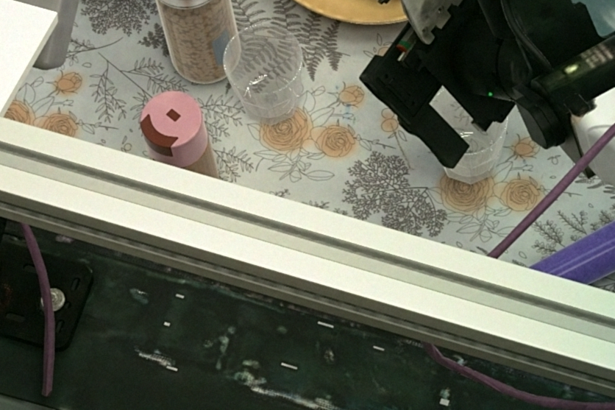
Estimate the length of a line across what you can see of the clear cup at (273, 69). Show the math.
Real size: about 5.8 cm
Endpoints: (232, 89), (302, 56)
Size in the image = sqrt((302 - 232)^2 + (89 - 56)^2) = 77 px
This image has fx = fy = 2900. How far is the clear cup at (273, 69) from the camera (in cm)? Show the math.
Depth = focal length * real size / size in the image = 2900 * 5.8 / 77 = 218.4 cm
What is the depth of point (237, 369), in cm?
215.5
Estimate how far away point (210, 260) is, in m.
1.104
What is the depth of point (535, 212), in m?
1.764
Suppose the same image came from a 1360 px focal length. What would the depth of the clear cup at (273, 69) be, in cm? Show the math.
Depth = focal length * real size / size in the image = 1360 * 5.8 / 77 = 102.4 cm
